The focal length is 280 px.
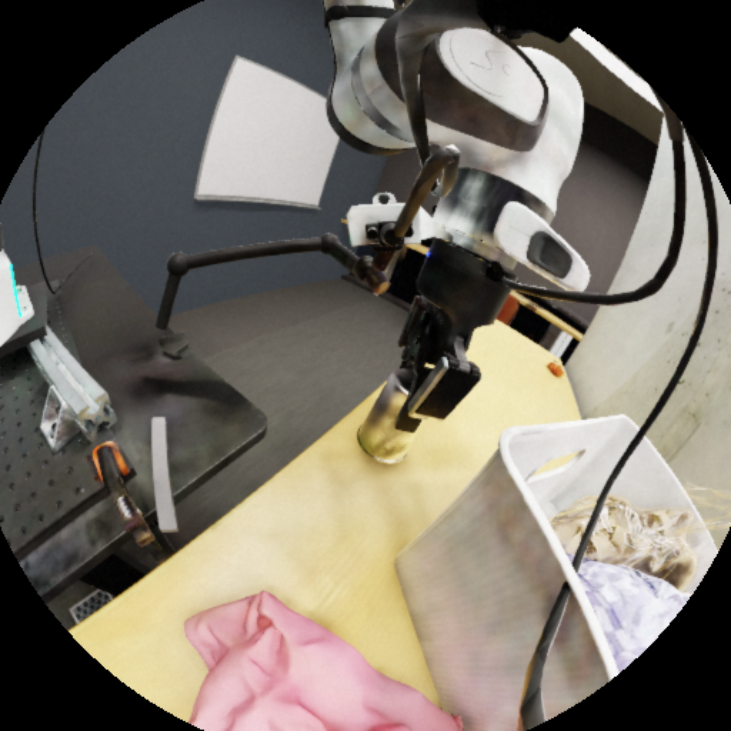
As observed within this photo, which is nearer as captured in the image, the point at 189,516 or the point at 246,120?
the point at 189,516

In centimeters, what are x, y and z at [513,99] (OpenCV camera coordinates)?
(7.6, -13.7, 7.8)

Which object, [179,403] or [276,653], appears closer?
[276,653]

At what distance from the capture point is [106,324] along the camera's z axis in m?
0.306

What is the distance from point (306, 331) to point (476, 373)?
186.1 centimetres

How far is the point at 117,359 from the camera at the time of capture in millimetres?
267

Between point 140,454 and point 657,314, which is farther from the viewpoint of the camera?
point 657,314

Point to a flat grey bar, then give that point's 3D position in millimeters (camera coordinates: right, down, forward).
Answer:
[164,491], at (-169, 106, 171)

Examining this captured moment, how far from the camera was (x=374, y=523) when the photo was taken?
0.230 m

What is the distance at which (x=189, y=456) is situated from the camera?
0.216m

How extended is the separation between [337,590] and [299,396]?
1.273 meters

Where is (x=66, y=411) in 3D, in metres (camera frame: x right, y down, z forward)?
(-0.274, 0.043, 0.141)

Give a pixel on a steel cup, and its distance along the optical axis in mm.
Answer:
(387, 407), 264 mm

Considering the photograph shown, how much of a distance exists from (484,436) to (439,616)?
30.0 cm

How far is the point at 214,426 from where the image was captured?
256 millimetres

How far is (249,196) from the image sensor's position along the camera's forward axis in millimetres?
1576

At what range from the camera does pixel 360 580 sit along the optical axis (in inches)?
7.04

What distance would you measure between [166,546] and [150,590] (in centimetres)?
5.6

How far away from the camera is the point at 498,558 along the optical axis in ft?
0.326
